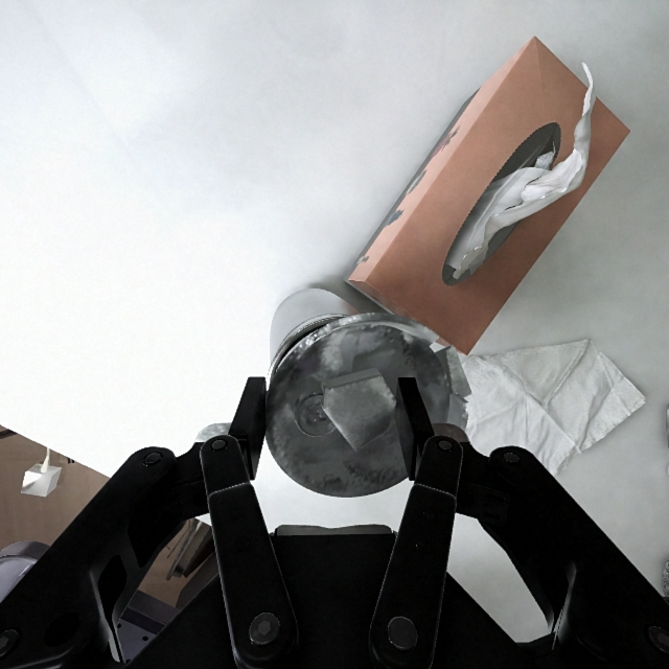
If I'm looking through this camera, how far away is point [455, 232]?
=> 0.316 metres
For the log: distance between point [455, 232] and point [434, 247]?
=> 0.021 metres
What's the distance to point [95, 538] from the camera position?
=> 0.090 metres
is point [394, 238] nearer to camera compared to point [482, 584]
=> Yes
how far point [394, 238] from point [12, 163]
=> 0.382 metres
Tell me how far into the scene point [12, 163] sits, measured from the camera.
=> 0.376 metres
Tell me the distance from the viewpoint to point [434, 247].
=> 0.316 metres
